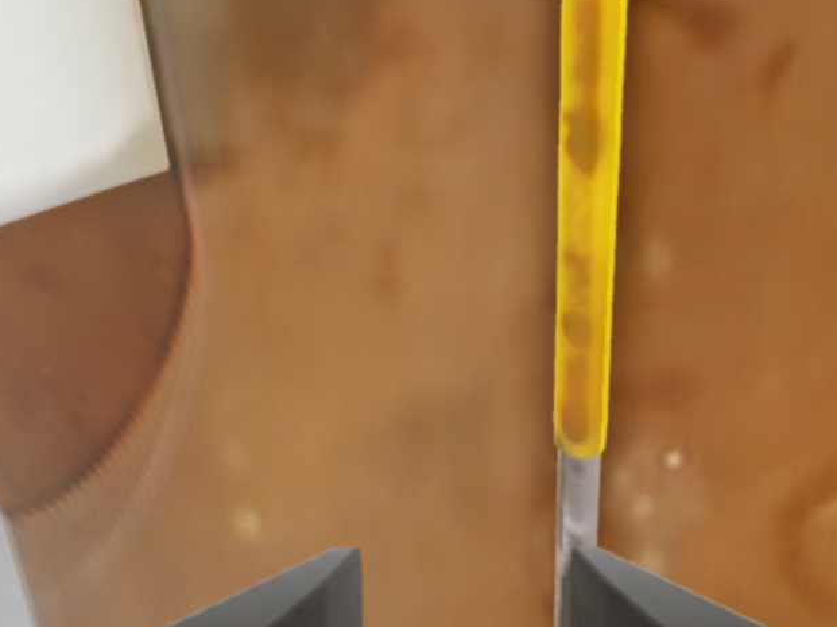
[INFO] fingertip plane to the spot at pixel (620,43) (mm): 35
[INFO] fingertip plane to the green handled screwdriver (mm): 33
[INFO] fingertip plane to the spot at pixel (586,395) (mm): 49
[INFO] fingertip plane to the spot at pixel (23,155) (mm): 32
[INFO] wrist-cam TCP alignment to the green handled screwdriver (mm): 18 to the right; 67 up
